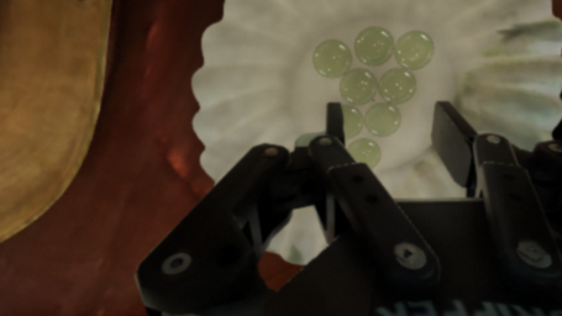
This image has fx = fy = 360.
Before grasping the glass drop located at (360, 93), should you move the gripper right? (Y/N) N.
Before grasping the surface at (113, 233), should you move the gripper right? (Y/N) N.
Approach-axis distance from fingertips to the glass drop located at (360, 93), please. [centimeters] 0.9
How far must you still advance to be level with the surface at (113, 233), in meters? 0.019
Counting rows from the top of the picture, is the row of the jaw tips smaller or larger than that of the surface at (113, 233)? Smaller.
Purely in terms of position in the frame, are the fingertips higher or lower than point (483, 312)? Higher.
